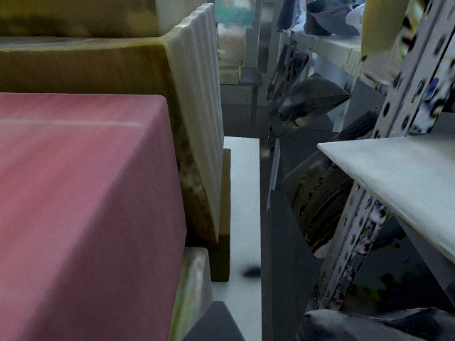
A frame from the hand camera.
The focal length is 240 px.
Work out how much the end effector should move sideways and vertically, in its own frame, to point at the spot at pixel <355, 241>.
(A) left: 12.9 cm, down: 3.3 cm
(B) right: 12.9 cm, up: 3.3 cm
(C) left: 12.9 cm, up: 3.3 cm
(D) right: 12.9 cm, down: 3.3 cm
D
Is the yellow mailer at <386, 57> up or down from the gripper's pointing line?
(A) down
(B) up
B
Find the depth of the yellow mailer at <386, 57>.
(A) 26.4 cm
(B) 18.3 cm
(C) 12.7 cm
B
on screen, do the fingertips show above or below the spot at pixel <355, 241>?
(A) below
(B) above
A
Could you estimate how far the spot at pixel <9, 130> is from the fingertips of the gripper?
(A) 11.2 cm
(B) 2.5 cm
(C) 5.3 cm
A
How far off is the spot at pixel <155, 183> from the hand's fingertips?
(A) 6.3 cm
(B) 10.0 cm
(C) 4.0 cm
A
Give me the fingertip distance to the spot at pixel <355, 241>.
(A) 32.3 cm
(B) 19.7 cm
B
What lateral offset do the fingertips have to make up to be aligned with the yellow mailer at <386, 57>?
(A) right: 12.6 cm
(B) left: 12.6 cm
A
